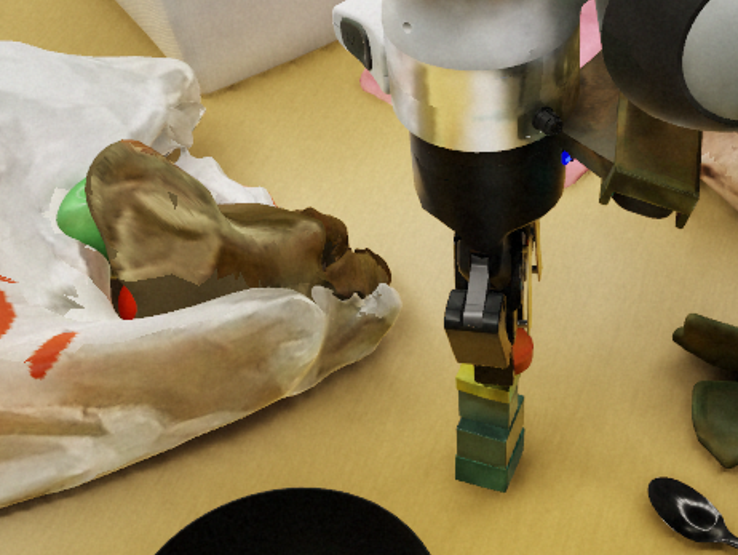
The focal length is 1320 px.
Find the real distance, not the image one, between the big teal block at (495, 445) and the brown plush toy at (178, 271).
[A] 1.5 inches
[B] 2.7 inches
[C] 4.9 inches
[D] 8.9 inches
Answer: D
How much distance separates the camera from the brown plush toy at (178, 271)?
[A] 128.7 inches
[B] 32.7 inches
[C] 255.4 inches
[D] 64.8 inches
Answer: B
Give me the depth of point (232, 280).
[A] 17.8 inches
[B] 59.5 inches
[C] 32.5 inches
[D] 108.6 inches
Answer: C
